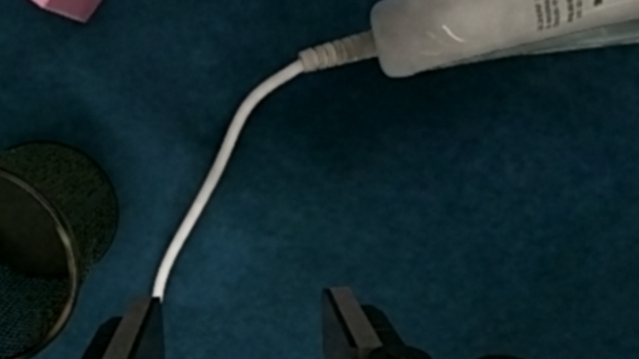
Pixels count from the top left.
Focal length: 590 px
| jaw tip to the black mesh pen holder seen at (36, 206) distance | 20.6 centimeters |
